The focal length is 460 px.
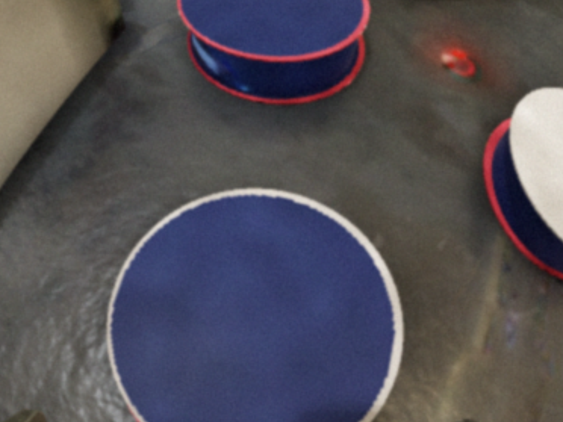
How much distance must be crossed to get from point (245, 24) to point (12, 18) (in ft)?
0.34

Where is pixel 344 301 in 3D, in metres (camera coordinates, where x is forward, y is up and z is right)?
(0.148, -0.030, 0.021)

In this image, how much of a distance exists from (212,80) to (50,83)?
80 millimetres

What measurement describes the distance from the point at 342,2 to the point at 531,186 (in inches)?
4.98

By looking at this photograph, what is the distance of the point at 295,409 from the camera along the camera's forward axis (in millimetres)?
131

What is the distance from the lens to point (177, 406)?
12.8 cm

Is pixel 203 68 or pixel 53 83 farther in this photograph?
pixel 203 68

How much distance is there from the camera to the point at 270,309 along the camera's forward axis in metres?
0.14

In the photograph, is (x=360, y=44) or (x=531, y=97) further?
(x=360, y=44)

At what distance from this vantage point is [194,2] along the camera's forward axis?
0.677 ft

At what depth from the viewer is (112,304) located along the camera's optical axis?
14.1 centimetres

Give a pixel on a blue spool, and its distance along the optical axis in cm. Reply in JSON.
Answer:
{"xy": [223, 285], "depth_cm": 14.7}

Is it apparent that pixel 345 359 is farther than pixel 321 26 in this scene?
No

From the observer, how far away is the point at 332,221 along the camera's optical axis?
0.527 feet

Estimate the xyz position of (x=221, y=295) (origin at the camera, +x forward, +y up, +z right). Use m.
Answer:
(0.145, -0.027, -0.019)

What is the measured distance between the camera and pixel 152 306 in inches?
5.58

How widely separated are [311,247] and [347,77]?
0.11 m

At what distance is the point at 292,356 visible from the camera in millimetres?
139
